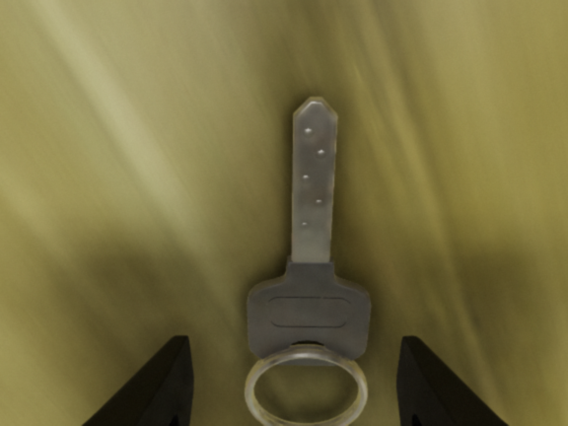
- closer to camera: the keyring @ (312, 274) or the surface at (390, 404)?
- The keyring @ (312, 274) is closest.
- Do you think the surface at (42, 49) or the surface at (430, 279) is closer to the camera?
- It looks like the surface at (42, 49) is nearer.
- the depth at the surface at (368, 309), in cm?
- The surface at (368, 309) sits about 11.3 centimeters away.
